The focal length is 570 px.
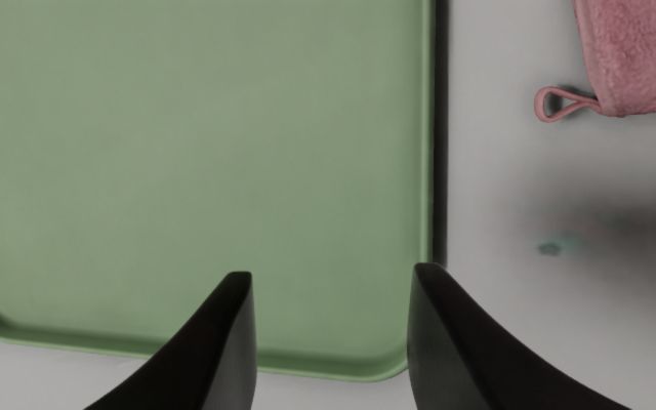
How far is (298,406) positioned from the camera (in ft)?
0.965

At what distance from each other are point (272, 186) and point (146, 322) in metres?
0.107

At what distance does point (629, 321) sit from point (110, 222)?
0.250 meters

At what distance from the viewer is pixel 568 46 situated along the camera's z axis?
225 millimetres

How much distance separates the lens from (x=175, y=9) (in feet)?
0.852

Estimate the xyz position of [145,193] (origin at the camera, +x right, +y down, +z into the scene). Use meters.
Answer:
(-0.092, -0.006, 0.286)

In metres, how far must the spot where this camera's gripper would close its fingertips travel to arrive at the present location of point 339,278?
0.145

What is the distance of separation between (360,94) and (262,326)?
124 millimetres

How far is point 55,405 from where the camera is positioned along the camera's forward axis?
1.104 feet

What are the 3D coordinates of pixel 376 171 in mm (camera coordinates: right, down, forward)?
(22, -15, 253)

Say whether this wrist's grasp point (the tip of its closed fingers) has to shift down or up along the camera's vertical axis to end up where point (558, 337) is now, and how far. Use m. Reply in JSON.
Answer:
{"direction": "down", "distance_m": 0.038}

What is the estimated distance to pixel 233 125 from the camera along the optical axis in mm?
265

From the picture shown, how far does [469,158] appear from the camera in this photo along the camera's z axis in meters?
0.244

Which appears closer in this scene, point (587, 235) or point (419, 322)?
point (419, 322)

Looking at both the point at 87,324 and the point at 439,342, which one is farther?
the point at 87,324

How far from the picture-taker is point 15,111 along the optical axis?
0.294 meters

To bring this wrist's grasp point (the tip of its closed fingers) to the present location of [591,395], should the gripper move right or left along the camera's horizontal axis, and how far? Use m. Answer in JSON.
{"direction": "right", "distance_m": 0.033}

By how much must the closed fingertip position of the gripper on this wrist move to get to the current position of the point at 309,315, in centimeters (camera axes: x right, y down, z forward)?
(-1.0, 3.3, 15.3)

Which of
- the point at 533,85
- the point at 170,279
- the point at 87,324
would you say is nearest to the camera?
the point at 533,85

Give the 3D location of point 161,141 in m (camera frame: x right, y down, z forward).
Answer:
(-0.081, -0.031, 0.277)

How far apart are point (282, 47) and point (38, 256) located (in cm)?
17.9

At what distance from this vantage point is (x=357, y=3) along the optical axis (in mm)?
239

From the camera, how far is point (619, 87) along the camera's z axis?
20.6 cm

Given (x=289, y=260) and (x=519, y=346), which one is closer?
(x=519, y=346)

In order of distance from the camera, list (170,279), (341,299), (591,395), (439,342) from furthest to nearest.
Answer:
(170,279) → (341,299) → (439,342) → (591,395)

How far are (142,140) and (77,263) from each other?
3.20 inches
